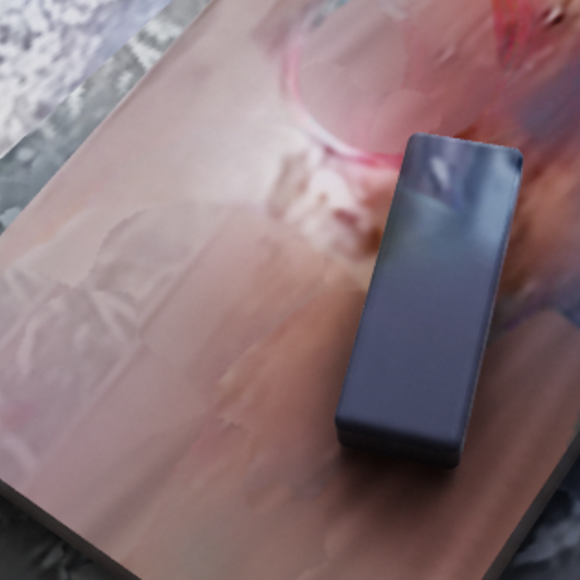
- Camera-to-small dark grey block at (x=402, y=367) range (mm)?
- 347 mm from the camera.
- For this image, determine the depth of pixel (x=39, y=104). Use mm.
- Roughly 1360 mm from the viewpoint.
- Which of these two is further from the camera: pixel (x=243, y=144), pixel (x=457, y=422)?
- Pixel (x=243, y=144).
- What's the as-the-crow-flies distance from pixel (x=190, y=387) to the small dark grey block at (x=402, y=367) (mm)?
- approx 55 mm
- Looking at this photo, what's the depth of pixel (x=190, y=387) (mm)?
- Somewhere near 368 mm.
